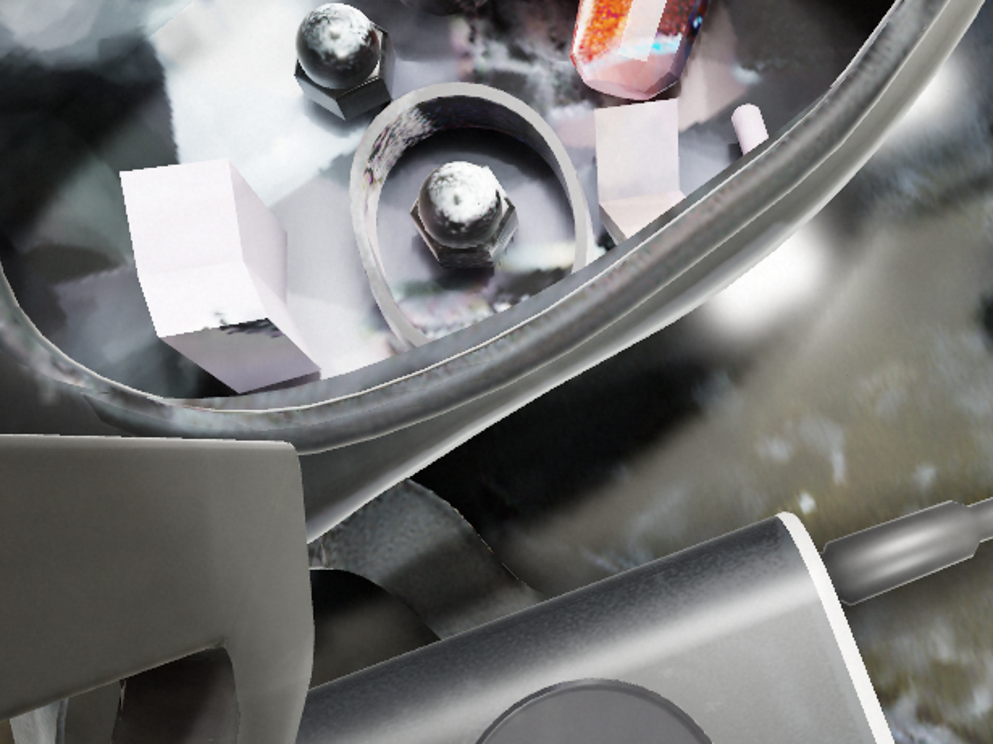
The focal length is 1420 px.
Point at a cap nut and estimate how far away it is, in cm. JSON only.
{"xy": [339, 42], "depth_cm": 27.7}
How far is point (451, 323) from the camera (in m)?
0.29
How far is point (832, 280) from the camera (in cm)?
30.9
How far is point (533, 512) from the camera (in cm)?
29.6
